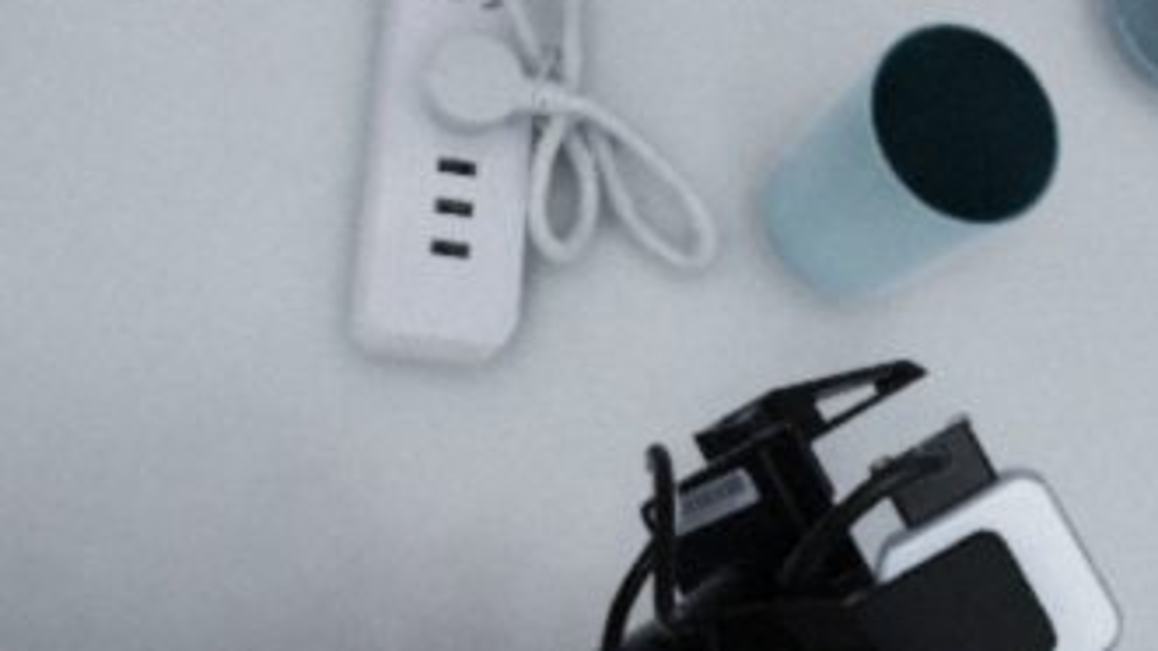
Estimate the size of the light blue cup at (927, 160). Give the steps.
True size ≈ 11.5 cm
Endpoints: (804, 283), (1028, 60)
Apparent size = √((1028 − 804)² + (283 − 60)²) = 316 px
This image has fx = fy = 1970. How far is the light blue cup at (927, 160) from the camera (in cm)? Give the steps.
Depth = focal length × true size ÷ apparent size = 1970 × 11.5 ÷ 316 = 71.7 cm
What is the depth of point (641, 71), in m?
0.72
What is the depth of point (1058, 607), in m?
0.41
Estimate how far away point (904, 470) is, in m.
0.39
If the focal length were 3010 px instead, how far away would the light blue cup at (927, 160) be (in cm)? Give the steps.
Depth = focal length × true size ÷ apparent size = 3010 × 11.5 ÷ 316 = 109.5 cm
